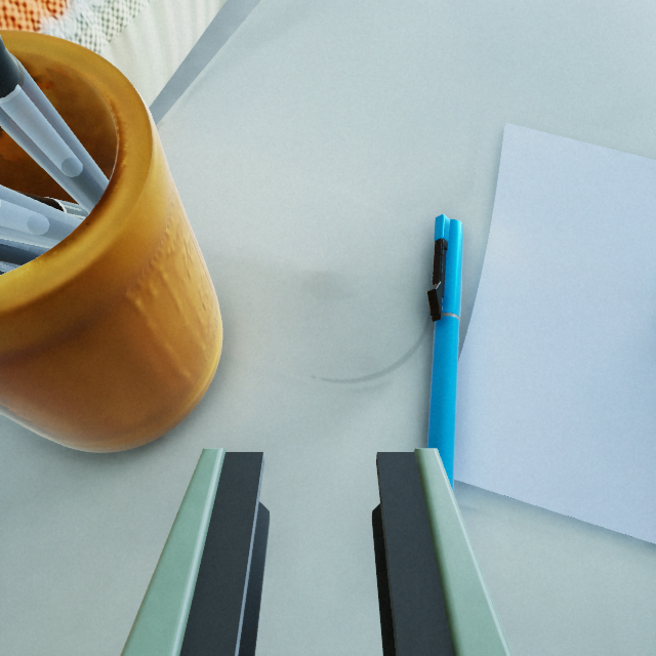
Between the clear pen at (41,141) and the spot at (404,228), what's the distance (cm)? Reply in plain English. roughly 19.2 centimetres
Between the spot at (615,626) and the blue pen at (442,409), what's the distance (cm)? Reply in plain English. roughly 9.8 centimetres
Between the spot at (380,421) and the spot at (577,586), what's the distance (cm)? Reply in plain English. roughly 9.5 centimetres
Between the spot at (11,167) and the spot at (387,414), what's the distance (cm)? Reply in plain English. roughly 17.1 centimetres
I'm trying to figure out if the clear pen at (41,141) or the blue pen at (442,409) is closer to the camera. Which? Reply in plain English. The clear pen sits closer.
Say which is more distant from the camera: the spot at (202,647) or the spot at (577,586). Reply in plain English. It would be the spot at (577,586).
